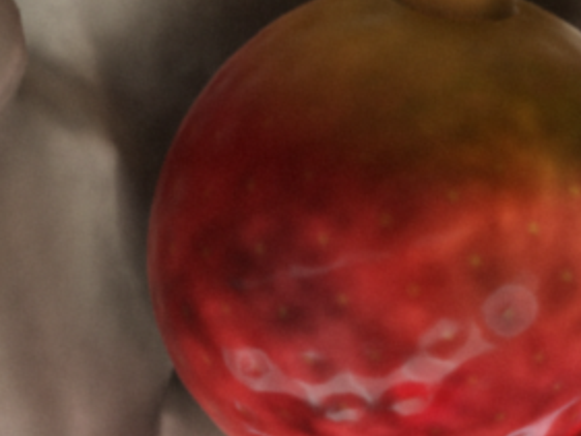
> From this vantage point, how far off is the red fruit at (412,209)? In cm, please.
roughly 20.0 cm
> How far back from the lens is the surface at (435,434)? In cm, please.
roughly 21.2 cm
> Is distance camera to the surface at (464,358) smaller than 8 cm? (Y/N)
N
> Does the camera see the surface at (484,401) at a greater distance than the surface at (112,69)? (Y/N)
N
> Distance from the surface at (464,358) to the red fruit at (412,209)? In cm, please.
roughly 2.0 cm
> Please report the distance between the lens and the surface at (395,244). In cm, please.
roughly 20.0 cm
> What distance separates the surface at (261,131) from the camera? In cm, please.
roughly 21.1 cm
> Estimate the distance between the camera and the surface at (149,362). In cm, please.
roughly 24.2 cm
